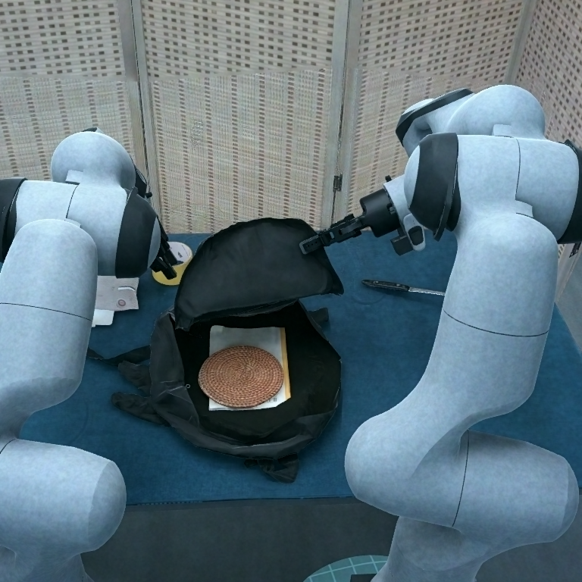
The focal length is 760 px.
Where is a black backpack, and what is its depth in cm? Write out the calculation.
Position in the image: (261, 263)
Opposite edges: (183, 437), (290, 218)
Apparent size = sqrt((290 - 183)**2 + (437 - 218)**2) = 244 px
Real size ~ 42.0 cm
Depth = focal length * real size / apparent size = 760 * 42.0 / 244 = 130.8 cm
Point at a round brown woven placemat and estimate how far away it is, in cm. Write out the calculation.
Position in the image: (221, 377)
Opposite edges: (198, 377), (283, 377)
Apparent size = 283 - 198 = 85 px
Real size ~ 15.4 cm
Depth = focal length * real size / apparent size = 760 * 15.4 / 85 = 137.7 cm
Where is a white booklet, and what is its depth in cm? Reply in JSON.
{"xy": [236, 337], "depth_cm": 147.8}
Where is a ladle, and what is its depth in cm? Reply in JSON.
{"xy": [382, 285], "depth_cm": 160.7}
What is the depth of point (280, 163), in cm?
173.3
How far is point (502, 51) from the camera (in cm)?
177.3
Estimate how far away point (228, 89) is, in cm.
166.6
